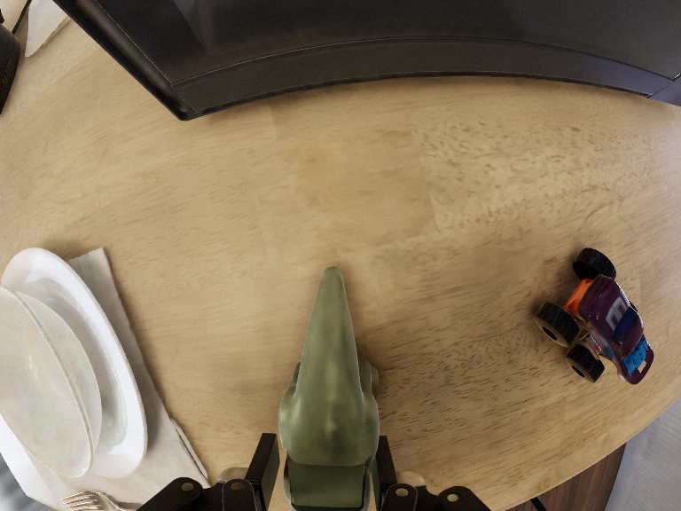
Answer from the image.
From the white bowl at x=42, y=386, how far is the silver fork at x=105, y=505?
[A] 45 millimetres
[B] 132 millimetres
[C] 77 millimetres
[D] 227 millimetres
[B]
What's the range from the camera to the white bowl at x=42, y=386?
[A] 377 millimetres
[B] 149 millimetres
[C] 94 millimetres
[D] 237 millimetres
[B]
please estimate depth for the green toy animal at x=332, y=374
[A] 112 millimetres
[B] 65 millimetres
[A]
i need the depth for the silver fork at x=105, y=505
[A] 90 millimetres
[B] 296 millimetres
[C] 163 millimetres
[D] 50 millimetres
[C]
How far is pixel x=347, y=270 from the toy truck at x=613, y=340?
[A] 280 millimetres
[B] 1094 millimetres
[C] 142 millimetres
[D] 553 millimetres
[C]
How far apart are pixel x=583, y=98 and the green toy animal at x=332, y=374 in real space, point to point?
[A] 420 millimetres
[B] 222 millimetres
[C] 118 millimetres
[B]
